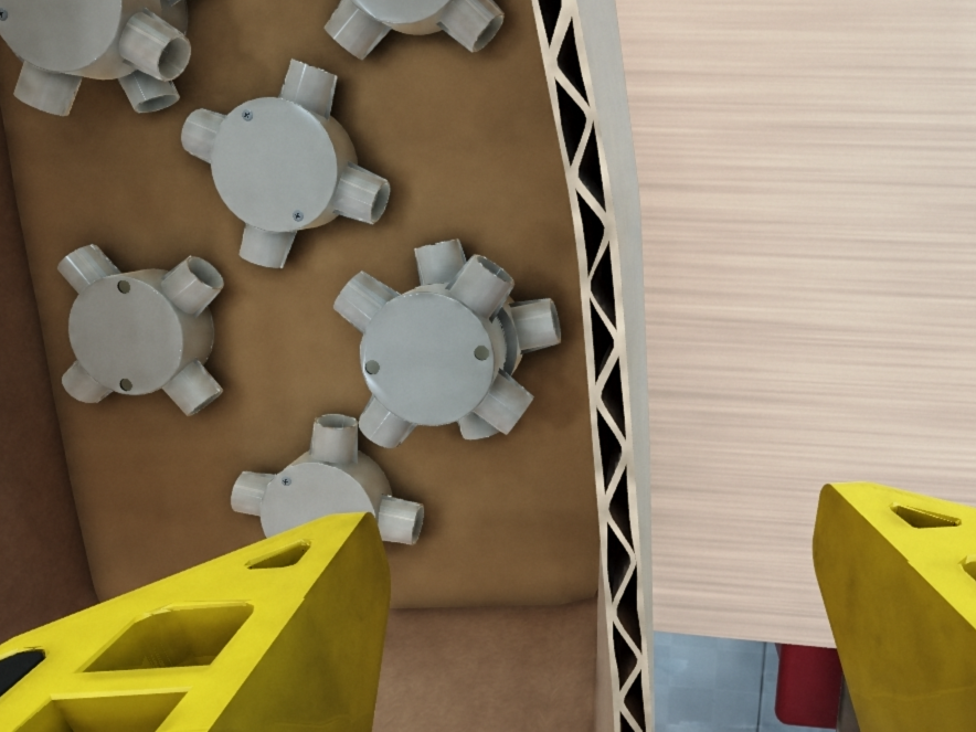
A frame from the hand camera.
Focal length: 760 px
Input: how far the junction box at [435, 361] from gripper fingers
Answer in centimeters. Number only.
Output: 25.4
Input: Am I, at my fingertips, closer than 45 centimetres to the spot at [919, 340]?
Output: yes
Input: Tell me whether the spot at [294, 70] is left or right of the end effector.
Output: left
